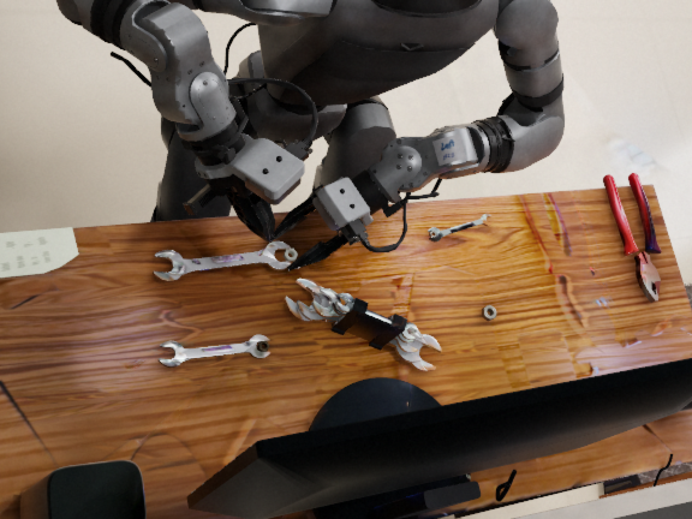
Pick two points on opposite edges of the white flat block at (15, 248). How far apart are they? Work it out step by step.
Actual size ≈ 5.0 cm
Edge pixels: (14, 232), (18, 276)
Size in the image = sqrt((18 - 14)^2 + (276 - 232)^2) = 44 px
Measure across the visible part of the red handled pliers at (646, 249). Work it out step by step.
Actual size ≈ 16.6 cm
Edge pixels: (642, 188), (651, 302)
Size in the image = sqrt((651 - 642)^2 + (302 - 188)^2) = 114 px
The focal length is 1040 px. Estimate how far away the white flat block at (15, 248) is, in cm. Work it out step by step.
Distance = focal length * actual size / size in the image = 1040 * 5.0 / 44 = 118.2 cm
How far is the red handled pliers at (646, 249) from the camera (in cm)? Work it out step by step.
Distance = focal length * actual size / size in the image = 1040 * 16.6 / 114 = 151.4 cm
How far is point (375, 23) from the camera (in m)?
1.032
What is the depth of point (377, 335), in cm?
121.7
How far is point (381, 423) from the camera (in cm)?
83.4
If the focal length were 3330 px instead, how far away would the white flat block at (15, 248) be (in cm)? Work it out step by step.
Distance = focal length * actual size / size in the image = 3330 * 5.0 / 44 = 378.4 cm
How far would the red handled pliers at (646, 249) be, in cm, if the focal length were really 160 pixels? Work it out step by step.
Distance = focal length * actual size / size in the image = 160 * 16.6 / 114 = 23.3 cm
